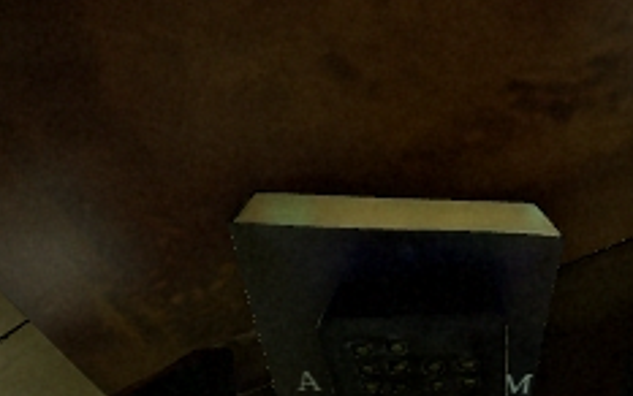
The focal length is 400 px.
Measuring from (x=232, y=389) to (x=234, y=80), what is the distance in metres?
0.119

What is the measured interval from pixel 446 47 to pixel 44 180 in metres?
0.173

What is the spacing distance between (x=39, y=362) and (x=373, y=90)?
0.712 meters

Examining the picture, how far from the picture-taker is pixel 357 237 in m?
0.134

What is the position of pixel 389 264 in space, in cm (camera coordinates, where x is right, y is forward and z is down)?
(2.6, 13.4, 2.3)

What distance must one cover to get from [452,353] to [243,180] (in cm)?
11.3

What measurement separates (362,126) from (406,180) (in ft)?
0.082

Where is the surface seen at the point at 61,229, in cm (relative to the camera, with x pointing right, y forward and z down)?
(-9.8, 22.7, 2.0)

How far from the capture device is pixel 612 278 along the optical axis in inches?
5.37

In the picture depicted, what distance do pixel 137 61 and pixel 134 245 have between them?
0.247ft

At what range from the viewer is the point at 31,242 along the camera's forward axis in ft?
0.770

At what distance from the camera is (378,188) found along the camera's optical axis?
16.7 centimetres

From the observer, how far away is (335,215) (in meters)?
0.145

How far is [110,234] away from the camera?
0.219 m

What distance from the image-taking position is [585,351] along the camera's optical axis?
0.494ft

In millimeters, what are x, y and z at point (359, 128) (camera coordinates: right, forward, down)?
(21, 165, -24)

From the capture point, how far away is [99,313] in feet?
0.769

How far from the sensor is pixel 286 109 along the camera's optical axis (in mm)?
174
